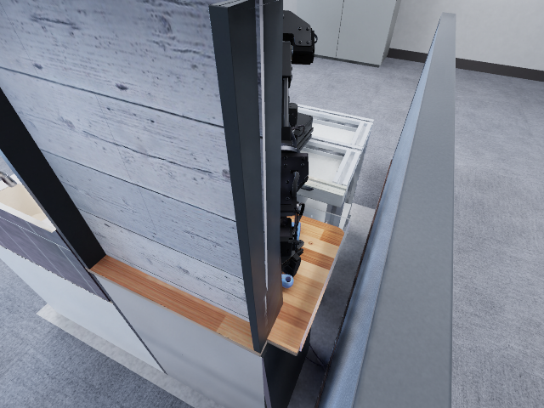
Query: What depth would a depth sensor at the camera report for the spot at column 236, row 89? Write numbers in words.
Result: sixteen centimetres
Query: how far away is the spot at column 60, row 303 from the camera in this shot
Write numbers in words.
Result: ninety-one centimetres
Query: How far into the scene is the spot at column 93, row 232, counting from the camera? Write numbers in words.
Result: fifty-one centimetres
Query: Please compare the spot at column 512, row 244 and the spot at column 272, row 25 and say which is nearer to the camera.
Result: the spot at column 272, row 25
